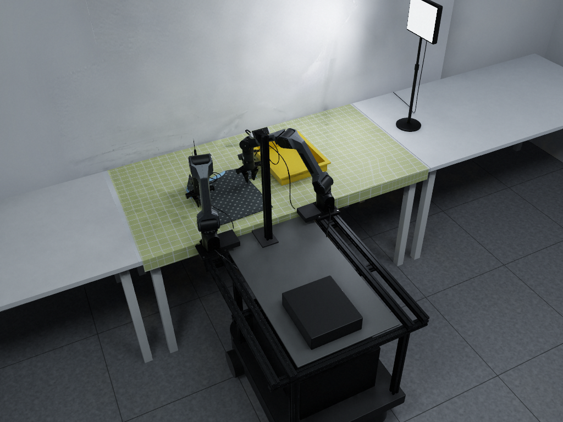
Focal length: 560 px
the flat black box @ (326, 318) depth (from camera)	2.2 meters
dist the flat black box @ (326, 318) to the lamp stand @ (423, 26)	1.7 meters
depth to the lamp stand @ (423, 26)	3.0 meters
